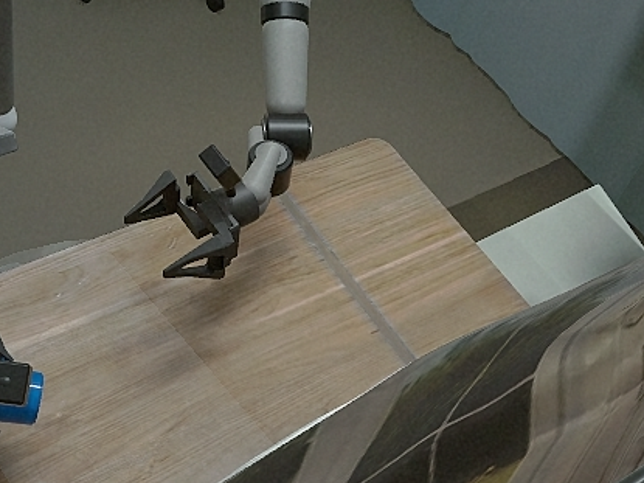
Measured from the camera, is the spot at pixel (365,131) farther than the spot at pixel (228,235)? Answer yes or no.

Yes

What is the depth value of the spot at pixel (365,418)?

That's 0.48 m.

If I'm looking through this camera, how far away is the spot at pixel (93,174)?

Looks like 2.74 m.

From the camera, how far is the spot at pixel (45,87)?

The spot at pixel (45,87) sits about 2.90 m away.

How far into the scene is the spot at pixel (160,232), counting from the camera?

It's 1.55 m away.

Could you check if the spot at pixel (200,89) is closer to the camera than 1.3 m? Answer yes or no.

No

